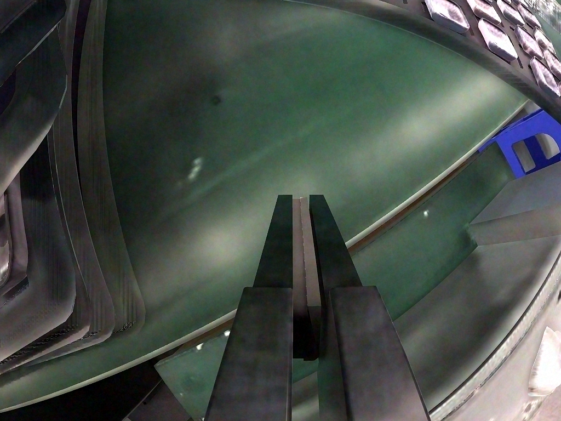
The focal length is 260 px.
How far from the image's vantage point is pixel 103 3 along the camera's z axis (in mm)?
143

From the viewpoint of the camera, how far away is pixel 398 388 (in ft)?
0.061

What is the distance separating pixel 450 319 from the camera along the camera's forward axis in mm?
149

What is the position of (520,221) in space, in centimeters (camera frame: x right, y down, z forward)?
(21.1, 0.9, 15.3)

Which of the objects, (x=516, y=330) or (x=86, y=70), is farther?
(x=86, y=70)

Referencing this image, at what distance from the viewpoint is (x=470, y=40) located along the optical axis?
0.131 meters

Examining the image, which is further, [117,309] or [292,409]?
[292,409]

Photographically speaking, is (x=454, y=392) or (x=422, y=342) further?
(x=422, y=342)

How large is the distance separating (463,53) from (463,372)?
224 millimetres

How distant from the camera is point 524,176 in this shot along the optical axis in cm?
20.8

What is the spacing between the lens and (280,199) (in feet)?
0.233

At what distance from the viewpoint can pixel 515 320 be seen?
0.095 metres

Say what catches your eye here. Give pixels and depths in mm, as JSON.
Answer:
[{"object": "white component", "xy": [503, 44], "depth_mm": 136}]

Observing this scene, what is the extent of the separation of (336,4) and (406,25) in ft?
0.182

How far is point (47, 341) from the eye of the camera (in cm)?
6.1

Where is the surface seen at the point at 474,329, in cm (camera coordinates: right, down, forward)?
(12.5, 7.7, 11.9)

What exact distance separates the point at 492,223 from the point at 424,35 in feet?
0.600

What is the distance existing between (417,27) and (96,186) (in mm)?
234
